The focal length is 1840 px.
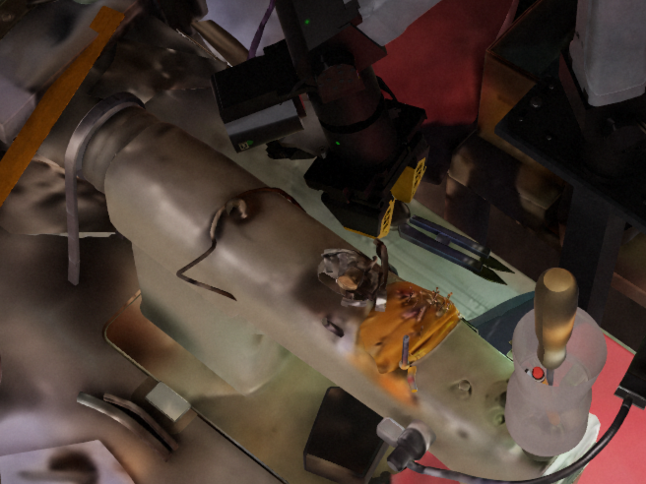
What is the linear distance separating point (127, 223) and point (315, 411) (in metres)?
0.237

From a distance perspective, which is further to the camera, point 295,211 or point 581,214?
point 581,214

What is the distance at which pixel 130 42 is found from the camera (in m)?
1.789

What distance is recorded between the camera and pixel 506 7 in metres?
2.077

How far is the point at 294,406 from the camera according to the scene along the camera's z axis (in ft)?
5.236

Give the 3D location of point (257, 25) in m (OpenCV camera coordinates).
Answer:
(-0.079, -0.261, 2.213)

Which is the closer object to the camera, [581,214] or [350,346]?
[350,346]

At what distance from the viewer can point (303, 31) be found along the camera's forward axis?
1397mm

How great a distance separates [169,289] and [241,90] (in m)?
0.202

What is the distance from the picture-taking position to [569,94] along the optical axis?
1.614 meters

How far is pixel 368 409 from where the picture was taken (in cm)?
155.6

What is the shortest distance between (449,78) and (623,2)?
1.966 feet

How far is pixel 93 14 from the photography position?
177.1 cm

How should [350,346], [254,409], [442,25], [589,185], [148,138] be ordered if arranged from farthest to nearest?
1. [442,25]
2. [589,185]
3. [254,409]
4. [148,138]
5. [350,346]

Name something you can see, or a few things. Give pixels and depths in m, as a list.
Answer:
- thread snips [467,263]: 1.588 m
- flat carton [33,70]: 1.739 m
- large scissors [3,19]: 1.761 m

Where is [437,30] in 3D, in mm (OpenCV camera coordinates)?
(128, -236, 2055)

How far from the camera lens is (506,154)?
2.072m
